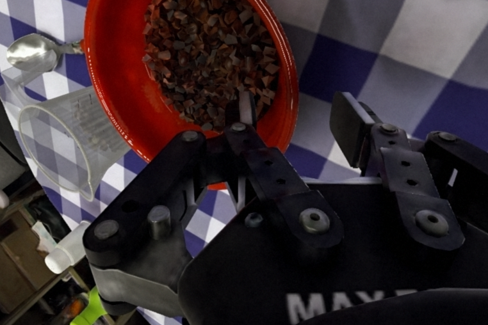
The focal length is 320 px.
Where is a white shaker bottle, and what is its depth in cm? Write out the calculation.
Position in the image: (70, 246)
Endpoints: (63, 238), (81, 257)
Apparent size = √((81 − 63)² + (257 − 238)²) = 26 px
True size ≈ 3.9 cm
Distance = focal length × true size ÷ apparent size = 320 × 3.9 ÷ 26 = 48.0 cm
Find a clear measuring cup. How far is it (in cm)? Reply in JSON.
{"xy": [67, 143], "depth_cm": 31.5}
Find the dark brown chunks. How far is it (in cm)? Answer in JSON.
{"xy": [246, 23], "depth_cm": 21.7}
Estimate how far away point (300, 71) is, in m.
0.23
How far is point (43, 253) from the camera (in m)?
1.37
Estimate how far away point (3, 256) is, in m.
1.29
